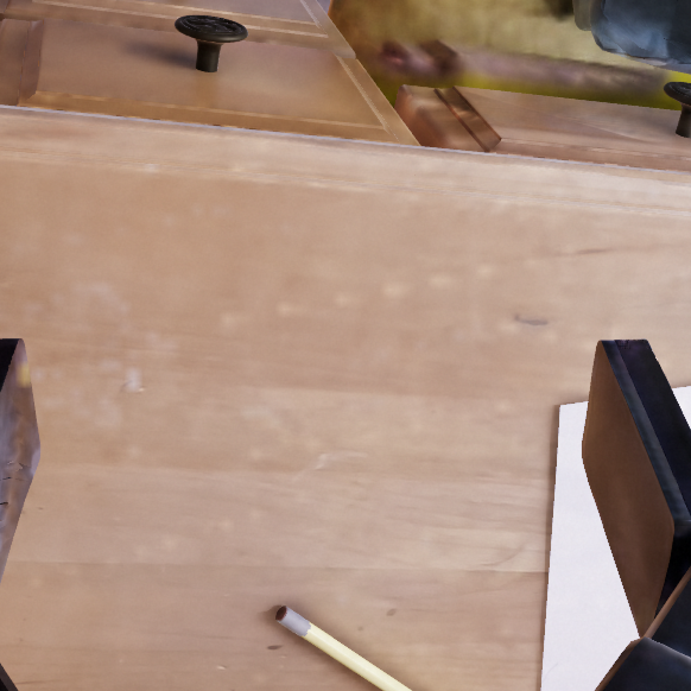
The yellow pencil at pixel (398, 688) — depth?
20.8 in.
Does pixel (5, 544) appear closer to the camera than pixel (500, 106) in this picture? (yes/no)
Yes.
Where along the depth axis is pixel (10, 399), counting from the camera?
5.8 in.
how far away is pixel (682, 121) from the yellow pencil at pixel (398, 688)
11.3 in.
Pixel (682, 121) — depth?
20.0 in.
Depth to pixel (569, 537), please.
20.0 in.
Okay, pixel (6, 369) versus pixel (252, 14): which one's closer to the camera?
Pixel (6, 369).
In the actual world, pixel (6, 369) is how far from pixel (500, 106)?
15.2 in.
